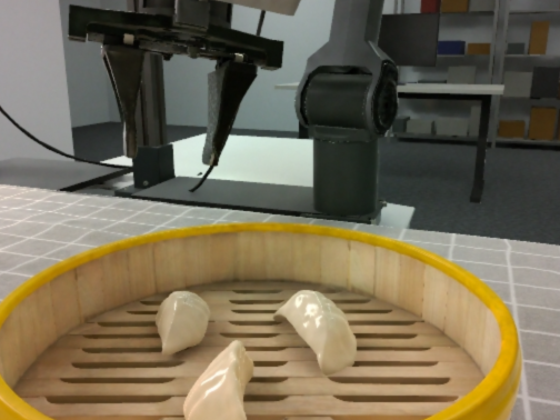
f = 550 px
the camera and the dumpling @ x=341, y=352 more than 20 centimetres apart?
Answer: yes
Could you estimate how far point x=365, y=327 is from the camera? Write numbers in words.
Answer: thirty centimetres
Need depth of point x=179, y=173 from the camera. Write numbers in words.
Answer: ninety-two centimetres
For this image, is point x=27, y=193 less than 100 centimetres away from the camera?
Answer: yes
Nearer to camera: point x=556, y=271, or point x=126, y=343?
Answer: point x=126, y=343
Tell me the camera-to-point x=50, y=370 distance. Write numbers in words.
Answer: twenty-five centimetres
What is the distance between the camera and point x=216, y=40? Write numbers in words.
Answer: thirty-seven centimetres
